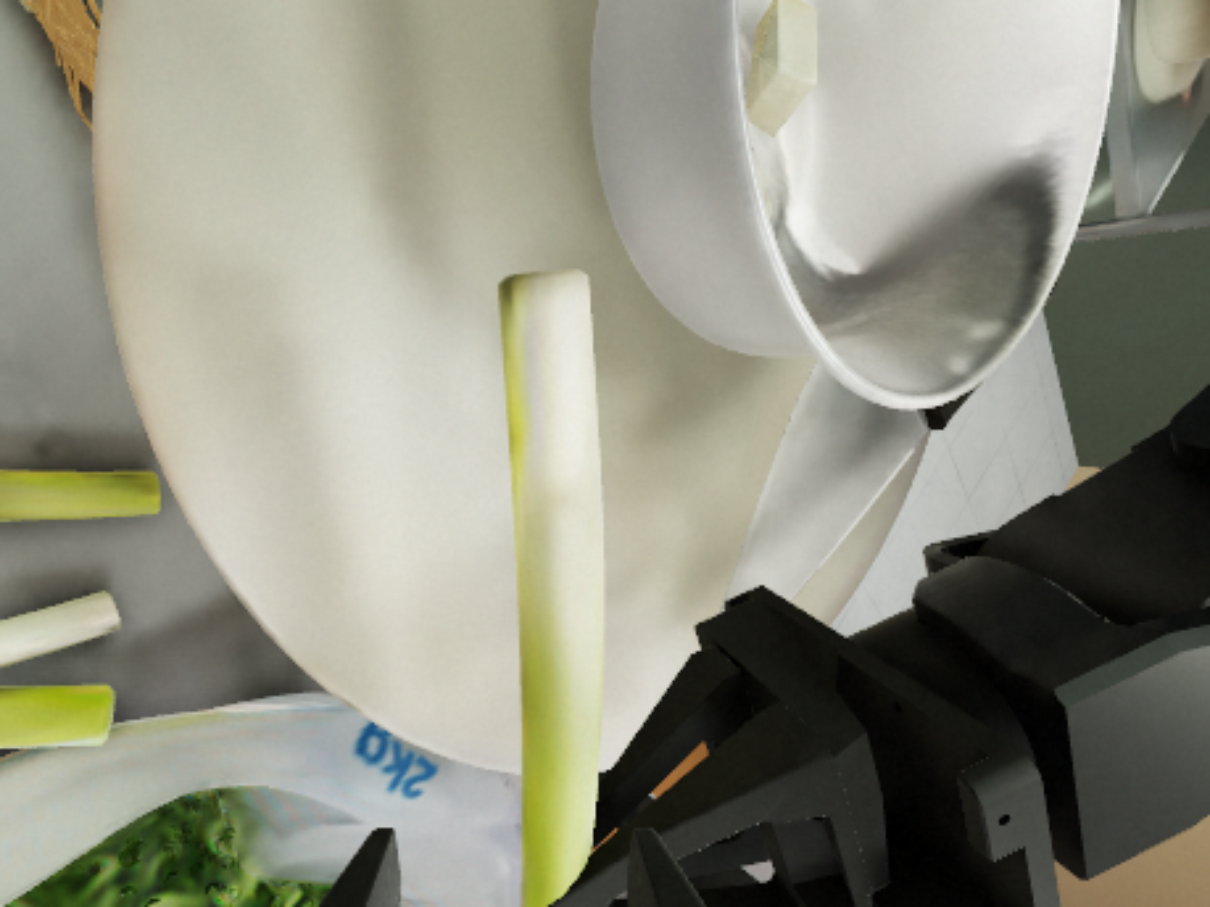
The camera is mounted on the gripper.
I'm curious how wide the tofu cube at 771,72 is. (in centimetres) Digits only.
=> 2.1
Compare the depth of the tofu cube at 771,72 and the stalk at 547,391. Which is farther?
=> tofu cube
Please compute the straight-line distance between the tofu cube at 771,72 and the stalk at 547,391. (in centimetres) Digits only.
=> 16.9
